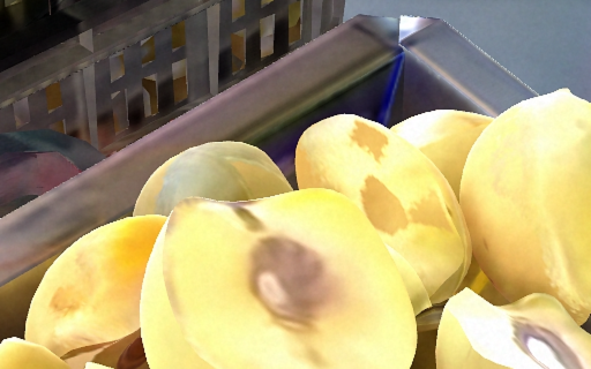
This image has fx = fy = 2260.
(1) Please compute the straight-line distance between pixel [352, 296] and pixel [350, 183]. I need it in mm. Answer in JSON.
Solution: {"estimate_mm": 106}
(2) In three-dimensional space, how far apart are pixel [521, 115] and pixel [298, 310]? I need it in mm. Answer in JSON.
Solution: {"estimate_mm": 131}
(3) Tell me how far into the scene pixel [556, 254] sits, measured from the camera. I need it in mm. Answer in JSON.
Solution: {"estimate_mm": 647}
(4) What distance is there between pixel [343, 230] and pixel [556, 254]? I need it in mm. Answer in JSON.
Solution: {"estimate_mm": 87}
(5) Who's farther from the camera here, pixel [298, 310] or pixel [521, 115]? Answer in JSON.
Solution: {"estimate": "pixel [521, 115]"}
